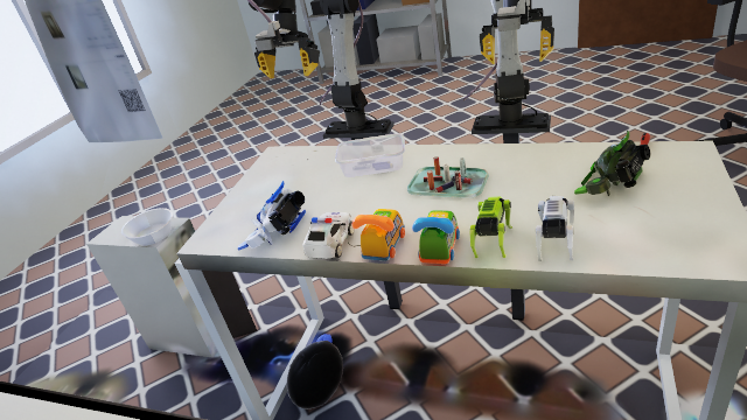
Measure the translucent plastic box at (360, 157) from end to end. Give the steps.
Real span ~ 18.0 cm
Edges: (336, 161), (404, 150)
Span in pixels = sqrt((404 - 336)**2 + (161 - 150)**2) = 69 px
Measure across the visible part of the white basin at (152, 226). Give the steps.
Real span ~ 16.0 cm
Edges: (126, 237), (172, 218)
Span in pixels = sqrt((172 - 126)**2 + (237 - 218)**2) = 50 px
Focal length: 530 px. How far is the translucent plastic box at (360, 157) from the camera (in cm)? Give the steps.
Depth = focal length * real span / span in pixels = 530 * 18.0 / 69 = 138.3 cm
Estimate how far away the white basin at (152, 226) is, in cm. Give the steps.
Depth = focal length * real span / span in pixels = 530 * 16.0 / 50 = 169.6 cm
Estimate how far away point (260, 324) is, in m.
2.090
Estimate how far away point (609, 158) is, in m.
1.141
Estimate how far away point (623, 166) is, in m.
1.079
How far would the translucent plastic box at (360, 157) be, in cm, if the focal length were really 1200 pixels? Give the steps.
Depth = focal length * real span / span in pixels = 1200 * 18.0 / 69 = 313.0 cm
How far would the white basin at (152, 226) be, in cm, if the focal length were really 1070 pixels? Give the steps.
Depth = focal length * real span / span in pixels = 1070 * 16.0 / 50 = 342.4 cm
